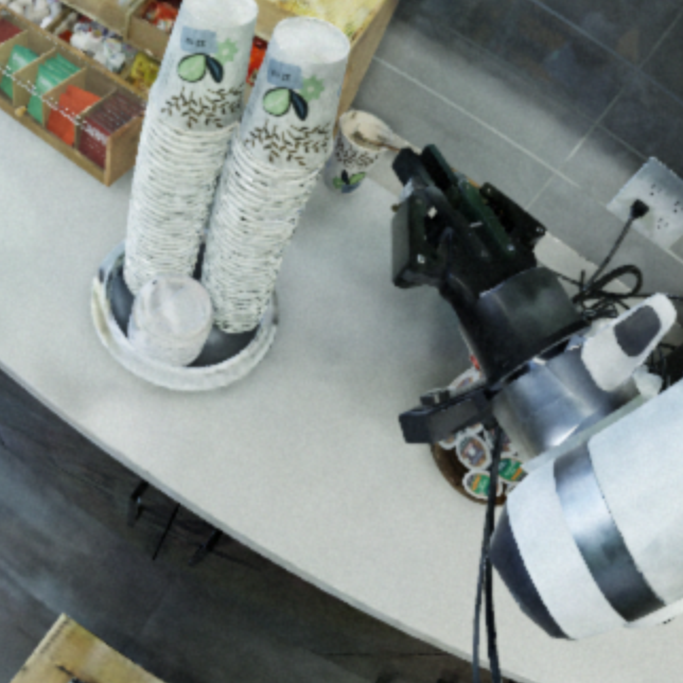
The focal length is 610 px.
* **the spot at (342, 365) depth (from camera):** 813 millimetres
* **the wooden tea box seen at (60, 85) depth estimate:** 745 millimetres
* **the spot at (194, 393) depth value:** 725 millimetres
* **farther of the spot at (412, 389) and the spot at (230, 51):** the spot at (412, 389)
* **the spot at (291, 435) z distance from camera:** 744 millimetres
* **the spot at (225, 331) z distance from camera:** 763 millimetres
